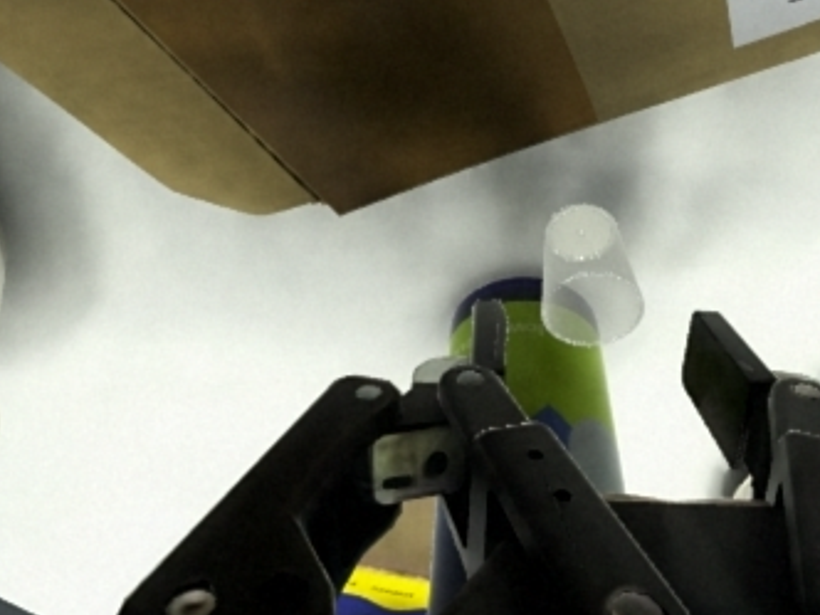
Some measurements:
In gripper coordinates, the offset from the fingertips to the spot at pixel <749, 206> is 50 mm to the right, 26 mm up and 33 mm forward.
Along the gripper's pointing direction, the small clear plastic cap lies ahead of the fingertips by 30 mm.
